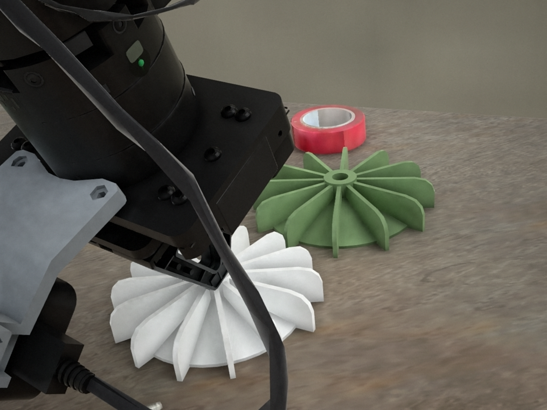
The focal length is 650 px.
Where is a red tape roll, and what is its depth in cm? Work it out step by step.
Location: (318, 135)
Edges: (291, 131), (365, 127)
Apparent span = √((365 - 291)² + (131 - 127)²) = 74 px
Actual span ≈ 5.4 cm
Depth = focal length · actual span / apparent span = 650 · 5.4 / 74 = 47.4 cm
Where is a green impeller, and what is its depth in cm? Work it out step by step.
Location: (337, 206)
Edges: (255, 214), (434, 189)
Apparent span = √((434 - 255)² + (214 - 189)²) = 181 px
Actual span ≈ 10.7 cm
Depth = focal length · actual span / apparent span = 650 · 10.7 / 181 = 38.4 cm
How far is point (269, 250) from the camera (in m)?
0.348
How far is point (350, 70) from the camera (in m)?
1.438
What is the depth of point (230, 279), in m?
0.314
